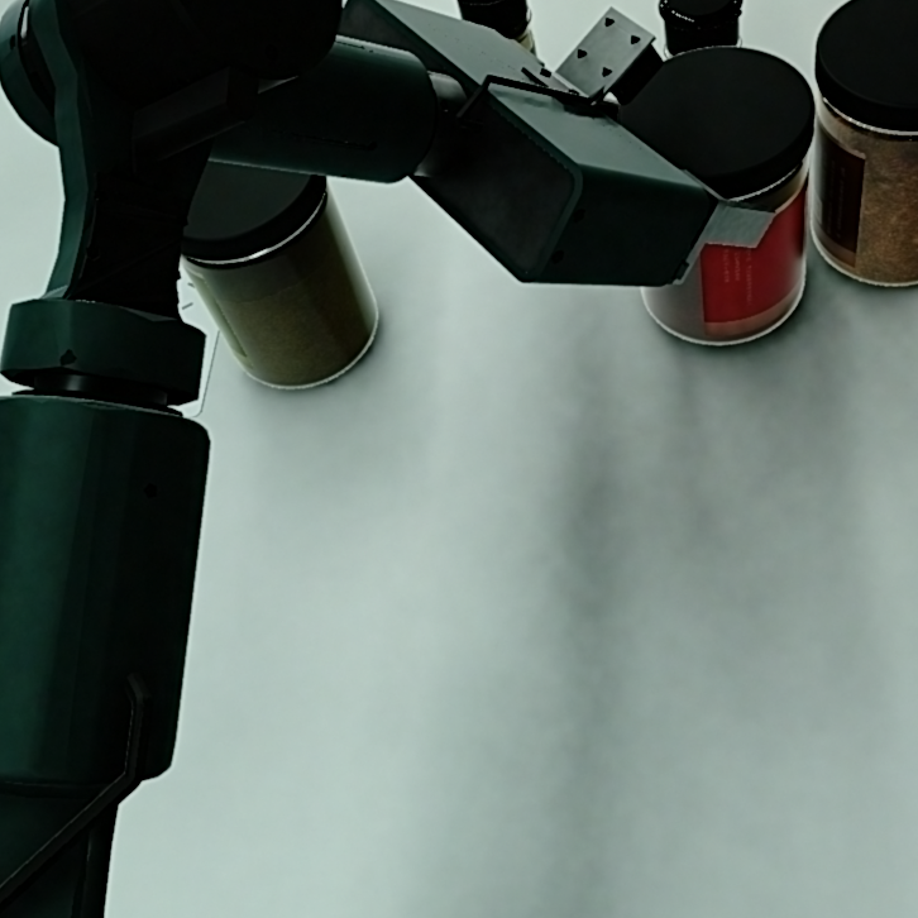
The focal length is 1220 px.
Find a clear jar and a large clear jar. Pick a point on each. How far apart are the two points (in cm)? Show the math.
Clear jar: at (902, 181), depth ≈ 54.8 cm
Large clear jar: at (292, 325), depth ≈ 60.4 cm
Gap across the image ≈ 28.9 cm
Depth gap = 60.4 - 54.8 = 5.6 cm
Distance = sqrt(gap across the image^2 + depth gap^2) = sqrt(28.9^2 + 5.6^2) = 29.4 cm
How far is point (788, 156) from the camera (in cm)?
51.4
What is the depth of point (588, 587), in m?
0.551
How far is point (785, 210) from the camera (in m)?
0.542
